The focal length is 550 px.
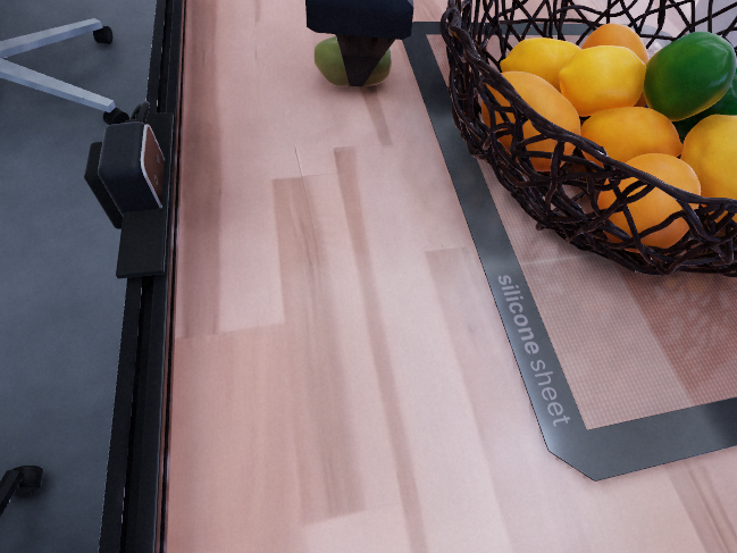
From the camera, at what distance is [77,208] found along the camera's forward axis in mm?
1439

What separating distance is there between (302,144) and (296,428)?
0.21 m

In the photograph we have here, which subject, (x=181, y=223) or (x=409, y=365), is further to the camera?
(x=181, y=223)

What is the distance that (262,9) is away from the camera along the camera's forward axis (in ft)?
1.65

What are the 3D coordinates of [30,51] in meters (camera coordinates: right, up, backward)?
(-1.013, 0.693, -1.792)

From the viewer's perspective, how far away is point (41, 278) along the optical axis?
1319 mm

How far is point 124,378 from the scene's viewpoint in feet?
0.90

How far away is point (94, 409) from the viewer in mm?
1153

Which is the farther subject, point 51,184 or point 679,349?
point 51,184

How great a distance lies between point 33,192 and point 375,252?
4.566ft

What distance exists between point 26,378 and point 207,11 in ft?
3.13

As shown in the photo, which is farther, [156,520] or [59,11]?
[59,11]

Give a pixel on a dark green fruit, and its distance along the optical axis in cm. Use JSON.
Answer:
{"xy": [689, 88], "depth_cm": 32.0}

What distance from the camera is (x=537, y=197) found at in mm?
294

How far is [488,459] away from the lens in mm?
274

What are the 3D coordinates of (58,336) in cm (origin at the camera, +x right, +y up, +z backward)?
(-61.7, -11.6, -123.9)

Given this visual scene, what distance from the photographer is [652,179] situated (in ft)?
0.76

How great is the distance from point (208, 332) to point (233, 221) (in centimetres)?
7.8

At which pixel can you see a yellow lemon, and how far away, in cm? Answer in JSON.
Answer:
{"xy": [580, 83], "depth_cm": 34.9}
